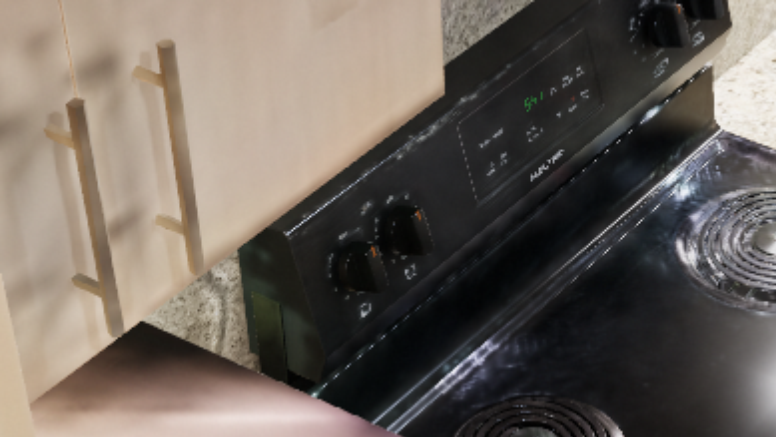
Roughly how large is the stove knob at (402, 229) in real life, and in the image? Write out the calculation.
Physical size ≈ 4.3 cm
Opposite edges: (385, 229), (428, 229)
Apparent size = 428 - 385 = 43 px
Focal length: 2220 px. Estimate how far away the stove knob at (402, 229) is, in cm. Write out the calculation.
Depth = focal length * physical size / apparent size = 2220 * 4.3 / 43 = 222.0 cm
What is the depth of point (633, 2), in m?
2.454
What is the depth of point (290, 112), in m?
1.662
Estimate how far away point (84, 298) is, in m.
1.544
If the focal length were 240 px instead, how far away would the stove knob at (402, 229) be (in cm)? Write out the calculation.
Depth = focal length * physical size / apparent size = 240 * 4.3 / 43 = 24.0 cm
